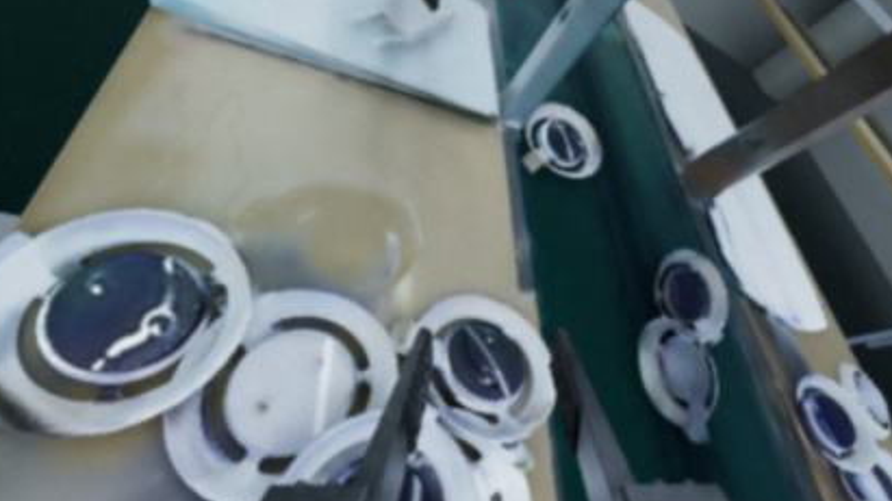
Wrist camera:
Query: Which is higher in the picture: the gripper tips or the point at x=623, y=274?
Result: The point at x=623, y=274 is higher in the picture.
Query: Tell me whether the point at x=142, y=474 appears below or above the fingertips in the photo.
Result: In the photo, the point at x=142, y=474 is below the fingertips.
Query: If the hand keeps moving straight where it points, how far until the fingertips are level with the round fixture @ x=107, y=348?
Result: It's 1 inch.
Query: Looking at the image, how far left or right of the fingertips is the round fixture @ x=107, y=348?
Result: That's 9 inches to the left.
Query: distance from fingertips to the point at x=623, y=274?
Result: 16 inches.
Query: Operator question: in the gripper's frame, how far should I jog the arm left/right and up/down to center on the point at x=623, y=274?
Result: Go 8 inches to the right and 4 inches down.
